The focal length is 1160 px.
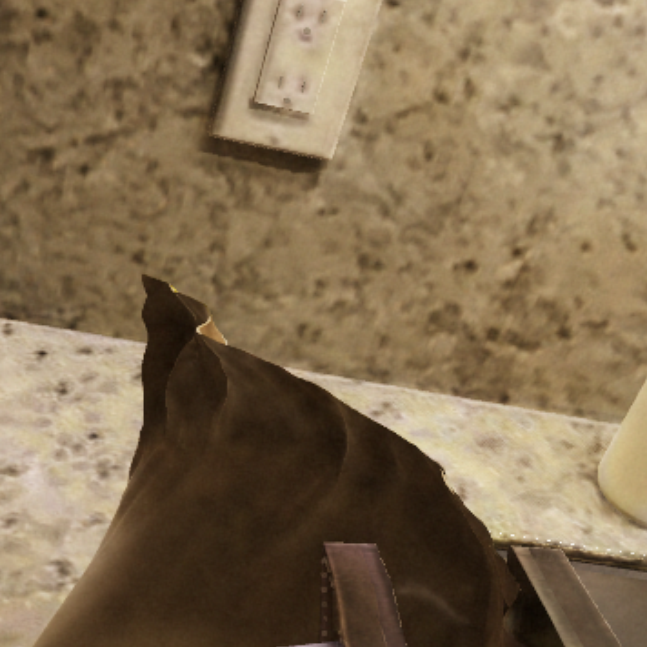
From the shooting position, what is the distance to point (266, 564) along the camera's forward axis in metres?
0.244

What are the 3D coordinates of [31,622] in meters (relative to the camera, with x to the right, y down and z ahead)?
(-0.132, 0.135, 0.519)

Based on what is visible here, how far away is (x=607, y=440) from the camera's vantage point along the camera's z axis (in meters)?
0.773

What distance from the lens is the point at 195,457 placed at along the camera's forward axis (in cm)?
30.9

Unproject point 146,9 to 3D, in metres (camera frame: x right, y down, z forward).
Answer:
(-0.092, -0.162, 0.596)

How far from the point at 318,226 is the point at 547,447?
0.208 meters

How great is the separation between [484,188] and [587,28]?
10.5cm

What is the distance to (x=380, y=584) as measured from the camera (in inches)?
5.88

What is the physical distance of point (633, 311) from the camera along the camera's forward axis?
741mm

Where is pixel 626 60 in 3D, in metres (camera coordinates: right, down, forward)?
(0.163, -0.142, 0.642)

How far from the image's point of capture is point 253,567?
24.7 centimetres

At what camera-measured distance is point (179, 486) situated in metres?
0.304

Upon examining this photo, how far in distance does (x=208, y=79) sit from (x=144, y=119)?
0.138 feet

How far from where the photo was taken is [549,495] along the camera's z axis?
70.7 cm

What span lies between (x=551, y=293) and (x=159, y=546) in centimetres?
48.6

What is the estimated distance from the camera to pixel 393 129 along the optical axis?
25.62 inches
